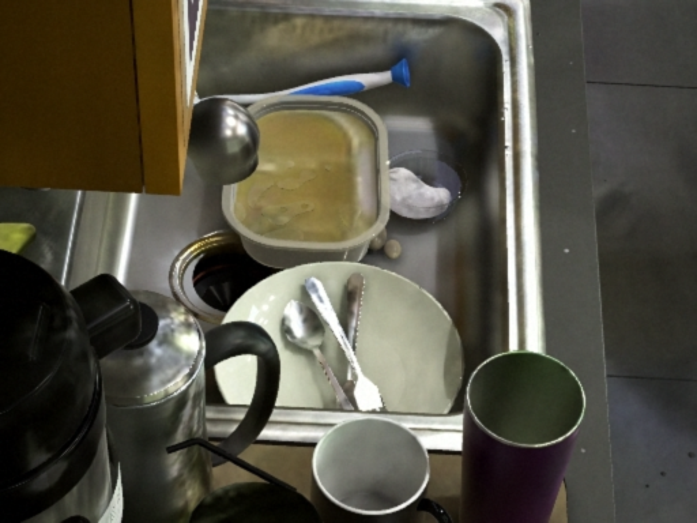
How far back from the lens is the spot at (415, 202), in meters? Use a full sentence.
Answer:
As far as I can tell, the spot at (415, 202) is 1.72 metres from the camera.
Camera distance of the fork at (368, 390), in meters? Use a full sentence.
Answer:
From the lens, the fork at (368, 390) is about 1.58 metres away.
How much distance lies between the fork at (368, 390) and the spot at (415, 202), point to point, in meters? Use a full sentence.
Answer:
The direct distance between the fork at (368, 390) and the spot at (415, 202) works out to 0.23 metres.
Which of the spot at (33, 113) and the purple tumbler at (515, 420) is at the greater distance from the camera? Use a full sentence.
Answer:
Comparing the spot at (33, 113) with the purple tumbler at (515, 420), the object at greater depth is the purple tumbler at (515, 420).
